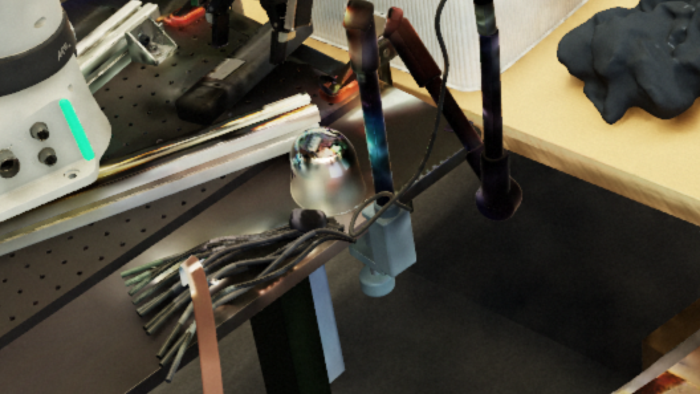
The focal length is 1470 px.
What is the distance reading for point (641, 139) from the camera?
1619mm

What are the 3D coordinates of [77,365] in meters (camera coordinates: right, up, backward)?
(-0.240, -0.148, -1.314)

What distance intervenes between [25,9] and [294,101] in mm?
293

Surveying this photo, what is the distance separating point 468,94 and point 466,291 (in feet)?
2.851

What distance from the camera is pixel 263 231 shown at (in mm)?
1423

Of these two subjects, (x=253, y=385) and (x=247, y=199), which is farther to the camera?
(x=253, y=385)

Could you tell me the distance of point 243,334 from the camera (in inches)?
99.94

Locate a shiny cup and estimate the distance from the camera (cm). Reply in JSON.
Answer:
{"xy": [337, 169], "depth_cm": 139.9}

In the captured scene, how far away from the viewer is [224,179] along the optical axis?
1.475m

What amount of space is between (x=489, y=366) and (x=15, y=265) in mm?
1148

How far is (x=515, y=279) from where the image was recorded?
2556 millimetres

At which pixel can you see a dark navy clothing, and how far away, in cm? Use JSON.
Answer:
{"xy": [650, 52], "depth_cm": 161.3}

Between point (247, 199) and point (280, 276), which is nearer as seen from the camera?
point (280, 276)

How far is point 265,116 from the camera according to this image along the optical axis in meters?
1.490

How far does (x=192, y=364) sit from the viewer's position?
2499 mm

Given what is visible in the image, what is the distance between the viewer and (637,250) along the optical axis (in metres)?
2.572

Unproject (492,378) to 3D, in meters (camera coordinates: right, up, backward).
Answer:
(0.230, -0.293, -2.380)

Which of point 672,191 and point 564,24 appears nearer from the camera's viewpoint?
point 672,191

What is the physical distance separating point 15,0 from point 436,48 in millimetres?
564
